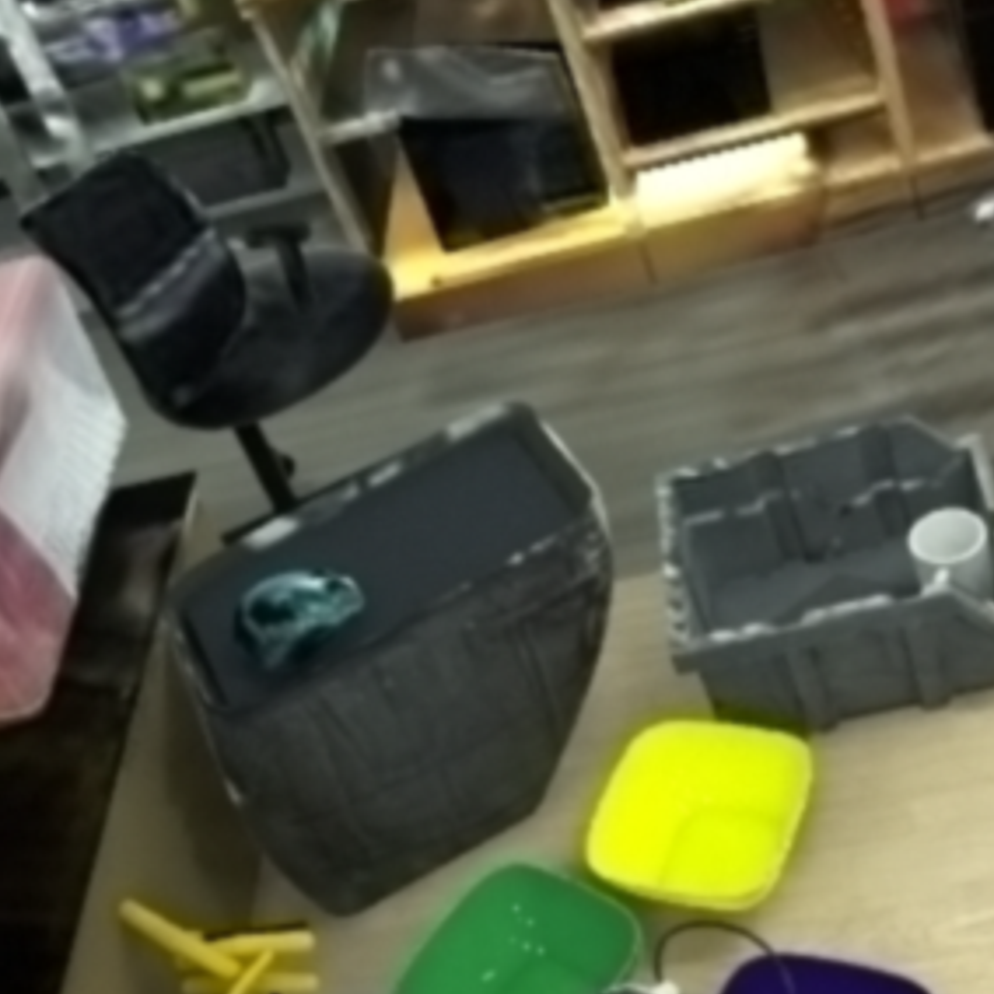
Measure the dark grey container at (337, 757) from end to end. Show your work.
True span ≈ 42.7 cm
Edge pixels: (220, 769), (612, 556)
Apparent span = sqrt((612 - 220)^2 + (769 - 556)^2) = 446 px
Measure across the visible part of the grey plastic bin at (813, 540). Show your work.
True span ≈ 30.0 cm
Edge pixels: (807, 438), (873, 713)
Apparent span = sqrt((873 - 807)^2 + (713 - 438)^2) = 283 px
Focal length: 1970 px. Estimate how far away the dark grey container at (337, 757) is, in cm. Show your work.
Distance = focal length * true span / apparent span = 1970 * 42.7 / 446 = 188.6 cm
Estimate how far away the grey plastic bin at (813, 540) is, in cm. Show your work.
Distance = focal length * true span / apparent span = 1970 * 30.0 / 283 = 208.8 cm
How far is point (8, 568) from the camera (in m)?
1.849
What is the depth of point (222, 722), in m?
1.841
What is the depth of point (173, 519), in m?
2.064
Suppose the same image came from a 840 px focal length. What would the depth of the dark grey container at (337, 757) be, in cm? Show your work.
Distance = focal length * true span / apparent span = 840 * 42.7 / 446 = 80.4 cm
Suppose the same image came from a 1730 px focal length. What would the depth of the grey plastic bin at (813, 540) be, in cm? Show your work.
Distance = focal length * true span / apparent span = 1730 * 30.0 / 283 = 183.4 cm
